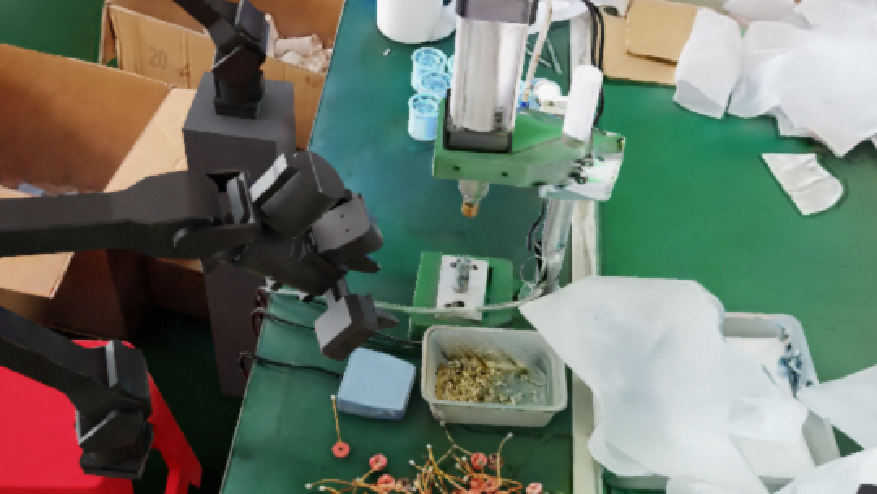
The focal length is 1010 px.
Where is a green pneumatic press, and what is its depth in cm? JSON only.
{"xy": [494, 69], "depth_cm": 99.9}
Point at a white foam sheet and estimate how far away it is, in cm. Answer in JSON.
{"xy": [663, 359], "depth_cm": 122.5}
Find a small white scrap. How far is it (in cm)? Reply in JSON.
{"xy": [822, 187], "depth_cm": 161.5}
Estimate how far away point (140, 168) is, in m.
1.84
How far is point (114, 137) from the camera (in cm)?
213.6
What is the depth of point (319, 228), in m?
0.99
